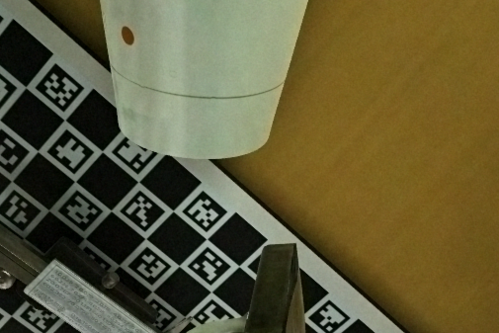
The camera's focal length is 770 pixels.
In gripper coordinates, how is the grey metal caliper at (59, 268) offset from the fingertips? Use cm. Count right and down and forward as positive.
(-16.0, 8.4, 15.5)
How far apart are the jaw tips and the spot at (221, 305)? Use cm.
22.4
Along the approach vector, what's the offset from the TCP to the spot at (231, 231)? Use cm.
17.0
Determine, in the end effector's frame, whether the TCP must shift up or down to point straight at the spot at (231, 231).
down
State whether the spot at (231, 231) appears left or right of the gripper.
left
